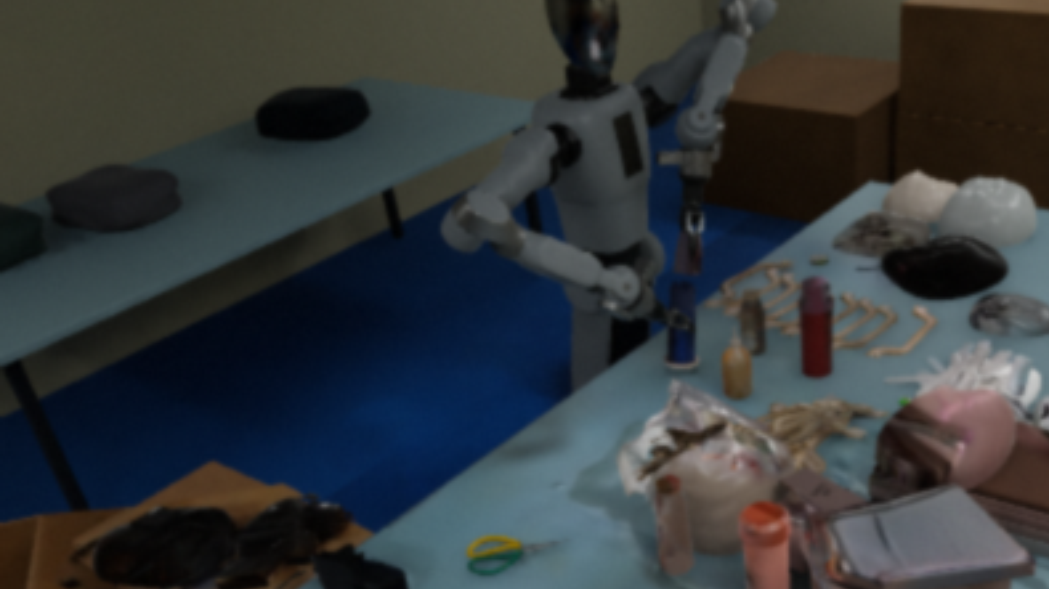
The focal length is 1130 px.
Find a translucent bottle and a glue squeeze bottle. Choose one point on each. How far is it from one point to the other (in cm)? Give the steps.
Translucent bottle: at (750, 325), depth ~ 274.5 cm
Glue squeeze bottle: at (736, 386), depth ~ 259.8 cm
Offset in the image plane ~ 16.2 cm
Depth offset = 274.5 - 259.8 = 14.7 cm
Total distance = sqrt(offset in the image plane**2 + depth offset**2) = sqrt(16.2**2 + 14.7**2) = 21.9 cm
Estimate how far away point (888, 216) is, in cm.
328.3
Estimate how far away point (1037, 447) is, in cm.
216.3
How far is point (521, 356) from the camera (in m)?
4.442
